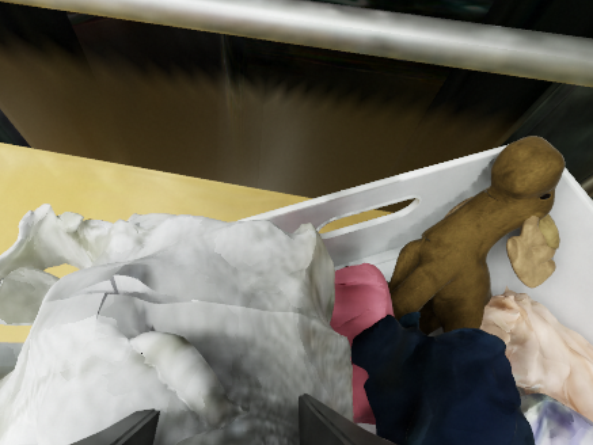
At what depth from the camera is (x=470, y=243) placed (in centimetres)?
33.6

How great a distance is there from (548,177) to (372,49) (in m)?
0.19

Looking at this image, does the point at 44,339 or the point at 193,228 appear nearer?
the point at 44,339

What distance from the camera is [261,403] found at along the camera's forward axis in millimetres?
95

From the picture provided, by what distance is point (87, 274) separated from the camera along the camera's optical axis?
0.363ft

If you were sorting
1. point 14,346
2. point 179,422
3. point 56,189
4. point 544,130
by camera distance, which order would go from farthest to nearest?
1. point 544,130
2. point 56,189
3. point 14,346
4. point 179,422

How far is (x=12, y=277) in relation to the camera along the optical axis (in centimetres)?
12.8

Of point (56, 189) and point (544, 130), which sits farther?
point (544, 130)

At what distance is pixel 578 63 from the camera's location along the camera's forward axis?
37.3cm

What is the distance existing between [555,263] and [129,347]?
0.37 metres

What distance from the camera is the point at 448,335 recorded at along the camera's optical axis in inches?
10.91

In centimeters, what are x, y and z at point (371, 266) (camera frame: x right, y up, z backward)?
(5.4, -3.7, -29.1)

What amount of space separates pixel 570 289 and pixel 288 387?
1.083 ft

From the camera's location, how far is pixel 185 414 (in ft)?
0.26

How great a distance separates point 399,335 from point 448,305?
0.10 m

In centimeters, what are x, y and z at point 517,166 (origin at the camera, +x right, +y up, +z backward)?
(15.9, 3.9, -30.3)

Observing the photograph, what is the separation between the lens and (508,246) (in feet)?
1.06
